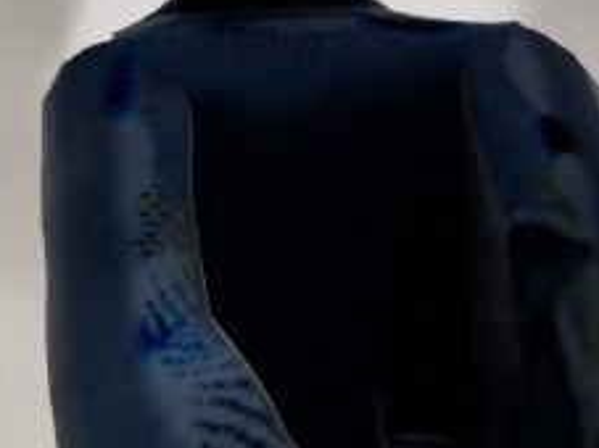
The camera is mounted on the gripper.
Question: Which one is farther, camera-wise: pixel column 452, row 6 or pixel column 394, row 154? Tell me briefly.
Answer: Looks like pixel column 452, row 6.

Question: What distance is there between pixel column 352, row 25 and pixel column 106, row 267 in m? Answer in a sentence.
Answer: That's roughly 0.078 metres.

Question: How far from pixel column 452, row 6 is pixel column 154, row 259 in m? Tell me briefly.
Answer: Around 0.450 metres.

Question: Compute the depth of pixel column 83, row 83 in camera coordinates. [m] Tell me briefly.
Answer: Close to 0.263 metres.

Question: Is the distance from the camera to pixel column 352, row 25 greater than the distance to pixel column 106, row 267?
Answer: Yes

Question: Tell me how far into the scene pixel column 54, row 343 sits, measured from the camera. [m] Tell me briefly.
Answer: Around 0.222 metres.

